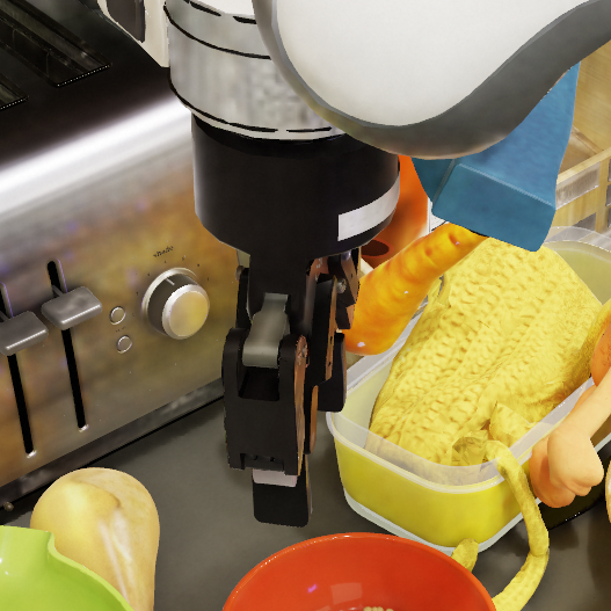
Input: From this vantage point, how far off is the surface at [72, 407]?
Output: 1.25 m.
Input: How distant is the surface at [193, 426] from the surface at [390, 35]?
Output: 0.73 m.
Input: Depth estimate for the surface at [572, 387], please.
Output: 1.27 m.
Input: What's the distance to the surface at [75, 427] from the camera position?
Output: 1.25 m.
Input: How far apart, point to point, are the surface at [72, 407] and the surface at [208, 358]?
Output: 0.09 m.
